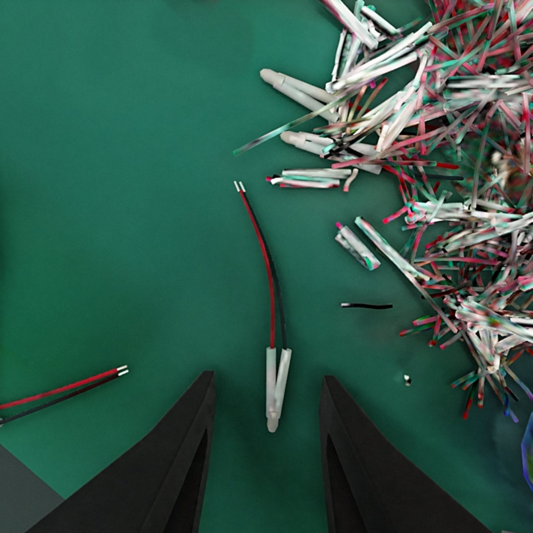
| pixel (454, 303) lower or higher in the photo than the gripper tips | Higher |
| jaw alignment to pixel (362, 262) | Right: 2.6 centimetres, up: 3.2 centimetres |
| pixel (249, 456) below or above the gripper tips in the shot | Below |
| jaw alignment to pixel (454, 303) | Right: 5.1 centimetres, up: 2.3 centimetres |
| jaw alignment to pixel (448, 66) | Right: 4.3 centimetres, up: 8.1 centimetres |
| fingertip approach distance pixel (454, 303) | 1.1 centimetres |
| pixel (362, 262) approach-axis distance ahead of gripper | 1.7 centimetres |
